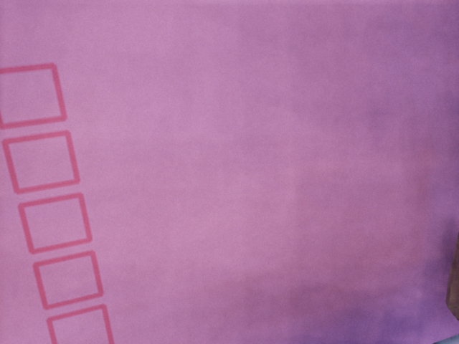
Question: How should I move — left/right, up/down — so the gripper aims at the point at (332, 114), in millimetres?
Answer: right 18 millimetres; up 20 millimetres

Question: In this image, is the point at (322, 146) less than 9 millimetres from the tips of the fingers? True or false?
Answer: false

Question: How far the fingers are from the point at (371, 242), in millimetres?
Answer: 28 millimetres

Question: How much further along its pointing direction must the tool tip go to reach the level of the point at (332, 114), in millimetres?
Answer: 7 millimetres

